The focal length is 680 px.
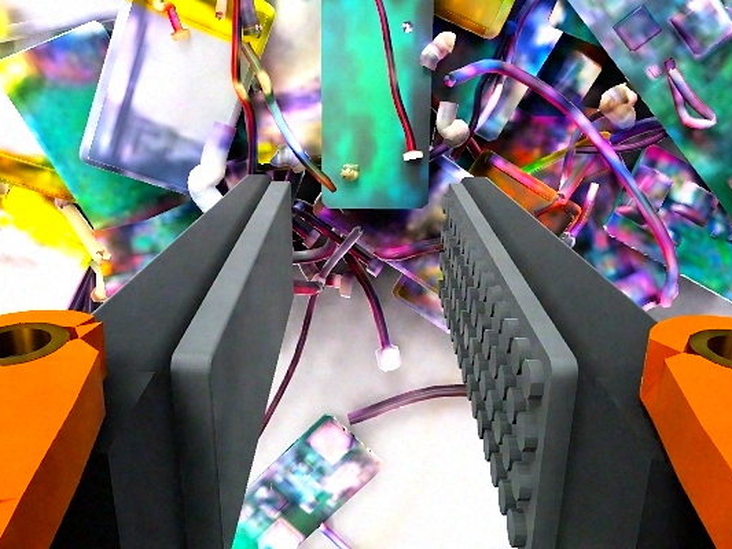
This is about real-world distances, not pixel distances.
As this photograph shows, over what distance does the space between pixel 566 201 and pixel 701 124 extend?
0.081ft

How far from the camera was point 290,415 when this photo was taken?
0.472 ft

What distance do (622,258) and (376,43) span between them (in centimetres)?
5.8

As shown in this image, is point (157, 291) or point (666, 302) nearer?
point (157, 291)

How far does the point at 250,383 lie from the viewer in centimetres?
6.9

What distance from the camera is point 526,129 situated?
0.416ft

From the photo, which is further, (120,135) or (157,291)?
(120,135)

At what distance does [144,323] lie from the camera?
5.4cm

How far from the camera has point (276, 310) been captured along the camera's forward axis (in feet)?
0.299

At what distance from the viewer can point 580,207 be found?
0.396 feet

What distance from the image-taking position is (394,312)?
13.9 centimetres

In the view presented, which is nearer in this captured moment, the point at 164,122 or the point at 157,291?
the point at 157,291

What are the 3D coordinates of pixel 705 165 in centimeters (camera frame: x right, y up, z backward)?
(5.8, 1.9, -11.8)

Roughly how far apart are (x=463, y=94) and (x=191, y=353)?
0.279 feet

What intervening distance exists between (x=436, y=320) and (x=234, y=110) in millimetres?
54

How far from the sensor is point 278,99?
111 mm

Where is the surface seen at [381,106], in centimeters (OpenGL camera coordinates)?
(0.2, 2.6, -10.7)
